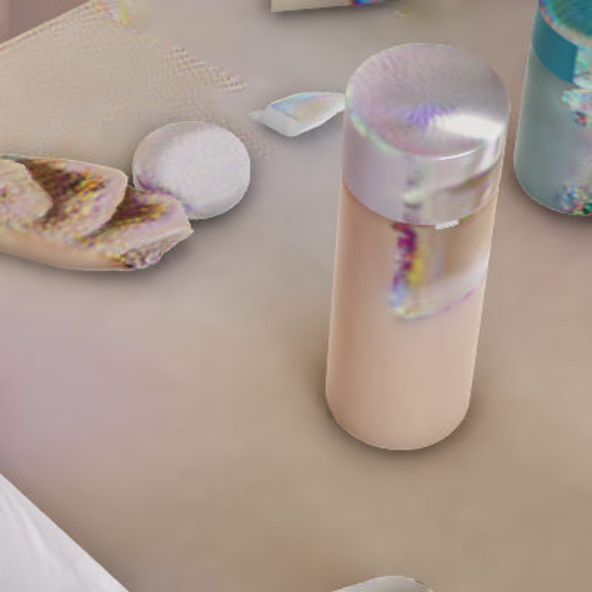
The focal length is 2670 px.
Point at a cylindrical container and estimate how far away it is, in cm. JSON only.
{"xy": [378, 381], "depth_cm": 116.9}
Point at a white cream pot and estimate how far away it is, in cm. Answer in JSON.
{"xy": [206, 170], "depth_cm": 130.3}
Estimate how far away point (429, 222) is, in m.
1.087
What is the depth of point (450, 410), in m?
1.192
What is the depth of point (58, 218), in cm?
127.7
